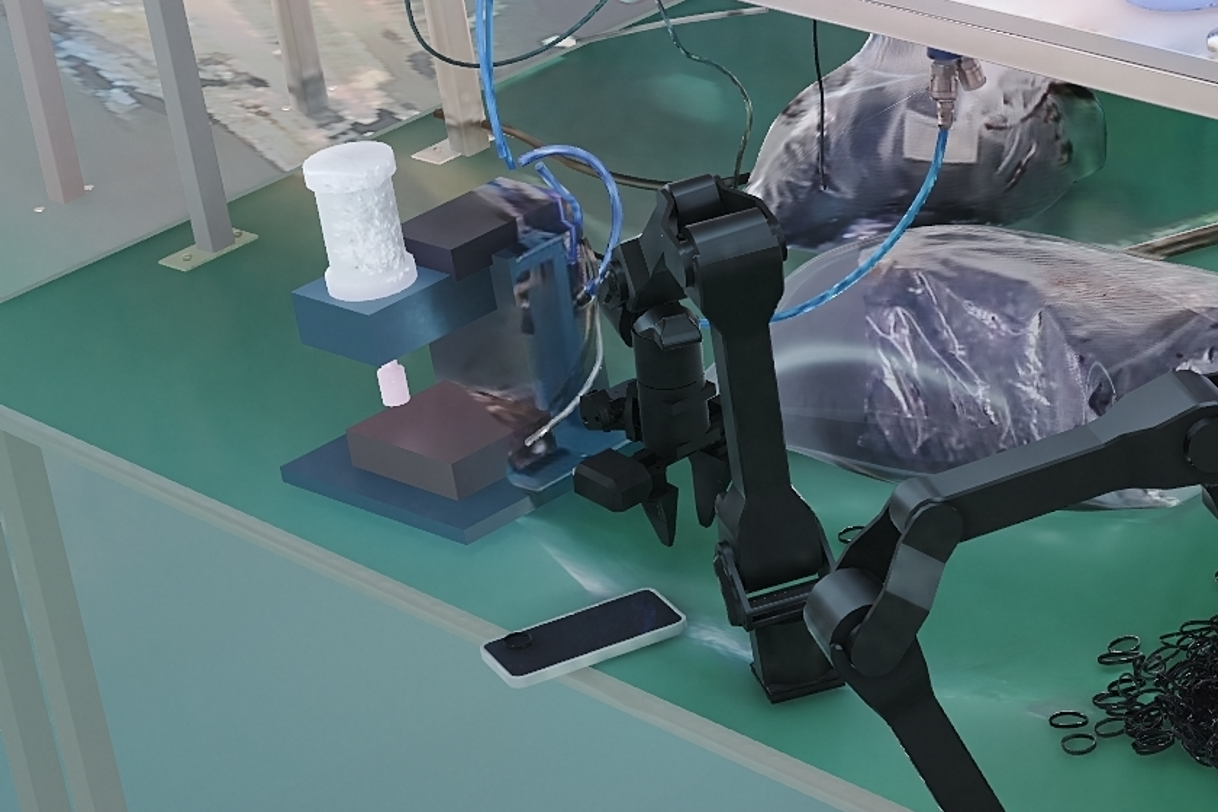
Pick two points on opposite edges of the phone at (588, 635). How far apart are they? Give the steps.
True span ~ 16.4 cm
Endpoints: (493, 668), (675, 606)
Span in the image = sqrt((675 - 493)**2 + (668 - 606)**2) = 192 px
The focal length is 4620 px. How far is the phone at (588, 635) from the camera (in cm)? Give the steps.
Depth = focal length * true span / span in the image = 4620 * 16.4 / 192 = 394.6 cm
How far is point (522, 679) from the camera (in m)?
3.756
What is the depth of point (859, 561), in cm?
300.4
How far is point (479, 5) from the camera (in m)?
4.075
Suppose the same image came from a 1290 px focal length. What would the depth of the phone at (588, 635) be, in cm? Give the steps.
Depth = focal length * true span / span in the image = 1290 * 16.4 / 192 = 110.2 cm
